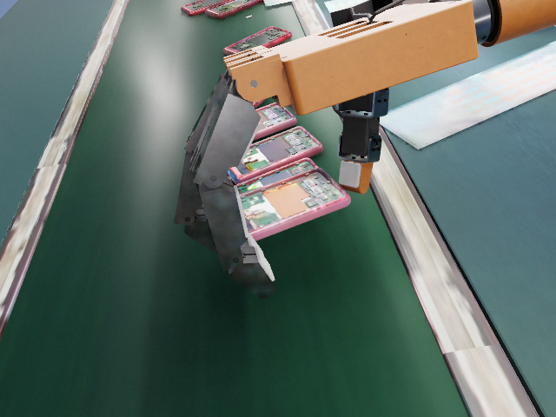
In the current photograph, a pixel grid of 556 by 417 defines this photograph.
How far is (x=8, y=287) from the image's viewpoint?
52.3 centimetres

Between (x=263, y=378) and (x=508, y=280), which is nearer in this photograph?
(x=263, y=378)

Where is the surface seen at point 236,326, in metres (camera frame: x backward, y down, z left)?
(-0.448, 0.107, 0.038)

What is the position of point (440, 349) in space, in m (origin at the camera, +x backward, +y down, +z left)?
(-0.400, 0.113, -0.130)

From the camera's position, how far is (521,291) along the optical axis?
429mm

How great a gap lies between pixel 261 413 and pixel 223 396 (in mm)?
35

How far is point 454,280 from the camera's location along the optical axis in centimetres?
44.8

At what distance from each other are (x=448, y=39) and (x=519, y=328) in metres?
0.237

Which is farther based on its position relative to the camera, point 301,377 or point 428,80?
point 428,80

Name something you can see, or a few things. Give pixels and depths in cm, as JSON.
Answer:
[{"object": "red framed electronics", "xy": [237, 7], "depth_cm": 108.5}, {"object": "sticker sheet", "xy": [430, 122], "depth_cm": 64.0}]

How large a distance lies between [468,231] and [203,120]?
0.921 ft

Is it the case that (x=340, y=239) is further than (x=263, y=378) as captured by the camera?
Yes

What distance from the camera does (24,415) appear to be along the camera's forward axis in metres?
0.408

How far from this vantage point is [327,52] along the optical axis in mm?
305

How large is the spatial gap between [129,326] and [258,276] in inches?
6.94

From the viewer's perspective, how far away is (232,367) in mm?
416

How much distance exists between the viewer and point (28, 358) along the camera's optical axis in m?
0.453

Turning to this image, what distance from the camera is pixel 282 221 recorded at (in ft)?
1.490
